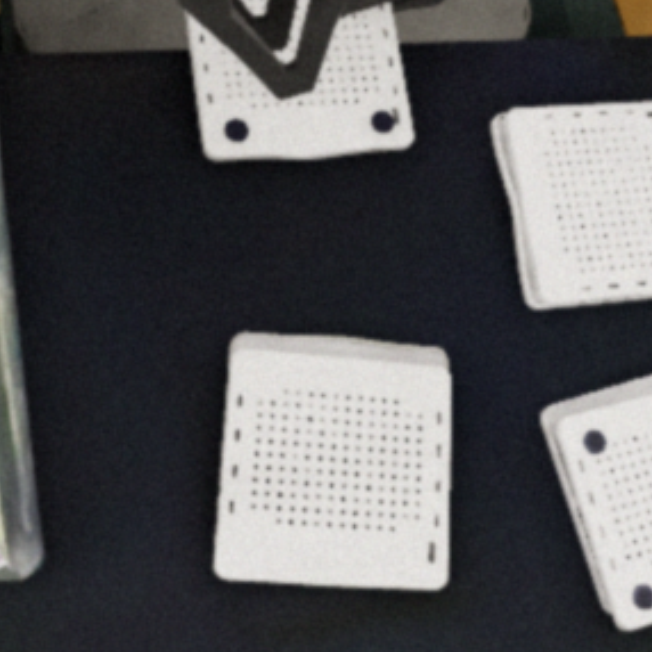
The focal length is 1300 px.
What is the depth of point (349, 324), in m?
0.616
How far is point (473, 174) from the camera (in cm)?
66.3
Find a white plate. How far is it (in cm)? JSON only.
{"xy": [530, 299], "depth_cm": 64.1}
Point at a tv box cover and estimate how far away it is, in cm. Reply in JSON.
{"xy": [564, 411], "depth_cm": 63.2}
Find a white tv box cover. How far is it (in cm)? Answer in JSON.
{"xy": [238, 539], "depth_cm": 55.8}
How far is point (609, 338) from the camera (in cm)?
65.5
